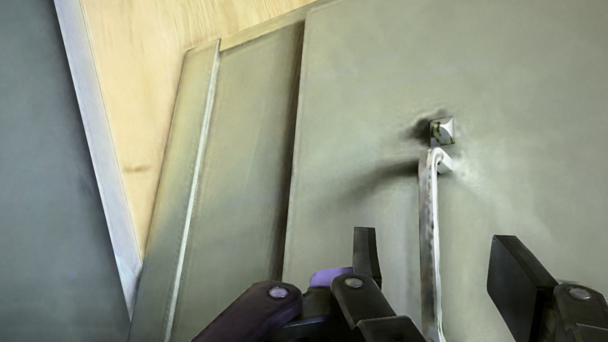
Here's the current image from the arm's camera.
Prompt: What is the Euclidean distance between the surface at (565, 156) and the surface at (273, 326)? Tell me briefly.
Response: Close to 153 millimeters.

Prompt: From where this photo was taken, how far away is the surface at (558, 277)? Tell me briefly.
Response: Approximately 184 millimeters.

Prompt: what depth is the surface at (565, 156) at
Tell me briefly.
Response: It's 199 millimeters away.

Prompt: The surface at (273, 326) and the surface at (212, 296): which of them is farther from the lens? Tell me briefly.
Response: The surface at (212, 296) lies farther out.

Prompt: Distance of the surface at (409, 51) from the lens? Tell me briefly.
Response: About 265 millimeters.

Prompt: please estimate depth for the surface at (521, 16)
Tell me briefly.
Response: The depth is 234 millimeters.

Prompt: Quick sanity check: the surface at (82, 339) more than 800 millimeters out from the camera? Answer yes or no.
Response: No

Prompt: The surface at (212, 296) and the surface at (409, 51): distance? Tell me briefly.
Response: Close to 184 millimeters.

